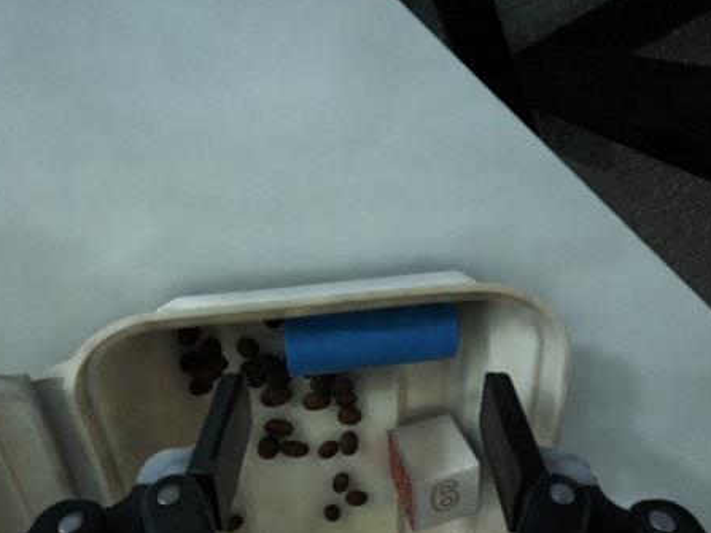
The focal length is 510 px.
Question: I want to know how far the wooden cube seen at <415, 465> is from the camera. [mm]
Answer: The wooden cube seen at <415, 465> appears at a camera distance of 209 millimeters.

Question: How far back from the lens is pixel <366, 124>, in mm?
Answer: Pixel <366, 124> sits 170 millimeters from the camera.

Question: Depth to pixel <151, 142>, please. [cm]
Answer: The distance between the lens and pixel <151, 142> is 16.3 centimeters.

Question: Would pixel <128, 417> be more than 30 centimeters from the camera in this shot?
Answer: nope

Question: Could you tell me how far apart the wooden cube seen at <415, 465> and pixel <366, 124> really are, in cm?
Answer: Measured in 3D, the distance from the wooden cube seen at <415, 465> to pixel <366, 124> is 13.5 centimeters.

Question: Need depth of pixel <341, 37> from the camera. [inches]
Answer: Pixel <341, 37> has a depth from the camera of 6.1 inches.

